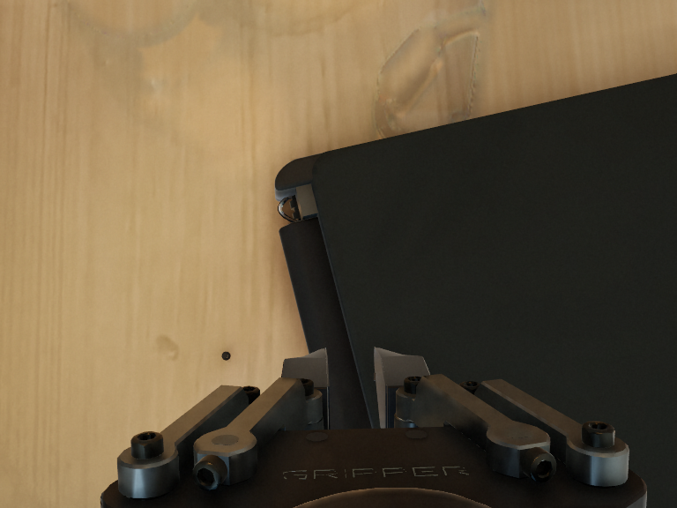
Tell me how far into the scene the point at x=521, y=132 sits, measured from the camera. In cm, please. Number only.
28.1

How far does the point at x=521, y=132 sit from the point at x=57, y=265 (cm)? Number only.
20.2

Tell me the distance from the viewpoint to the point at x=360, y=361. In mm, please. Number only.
262

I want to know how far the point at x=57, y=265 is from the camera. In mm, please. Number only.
290

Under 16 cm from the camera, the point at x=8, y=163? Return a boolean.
false

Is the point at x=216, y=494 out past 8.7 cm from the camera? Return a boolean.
true

